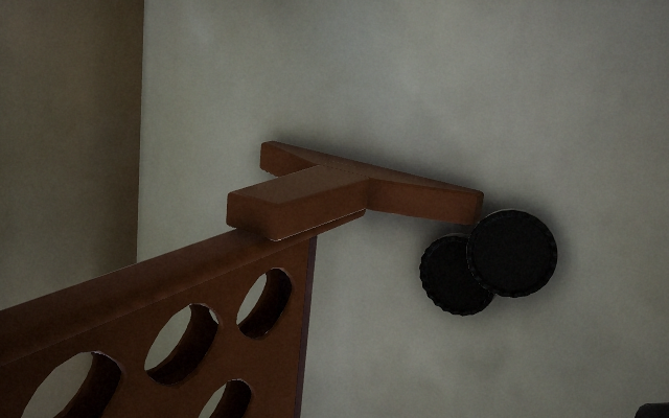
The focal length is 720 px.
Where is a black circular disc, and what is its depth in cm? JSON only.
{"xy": [508, 263], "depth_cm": 25.4}
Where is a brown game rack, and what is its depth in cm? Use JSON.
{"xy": [107, 321], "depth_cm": 17.9}
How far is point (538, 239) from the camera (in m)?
0.250
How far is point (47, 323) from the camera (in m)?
0.164
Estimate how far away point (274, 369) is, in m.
0.253
